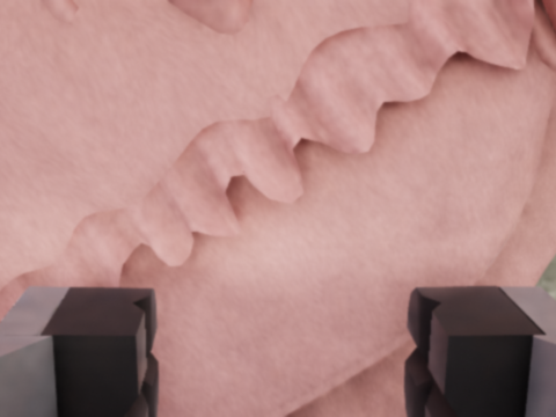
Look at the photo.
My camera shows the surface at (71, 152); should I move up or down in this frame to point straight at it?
Up

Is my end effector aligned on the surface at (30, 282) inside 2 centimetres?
Nope

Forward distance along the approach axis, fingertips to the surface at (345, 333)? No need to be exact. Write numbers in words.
Two centimetres

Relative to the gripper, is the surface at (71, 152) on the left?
Yep

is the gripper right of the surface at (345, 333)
Nope

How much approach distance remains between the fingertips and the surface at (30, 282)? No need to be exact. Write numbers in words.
Three centimetres

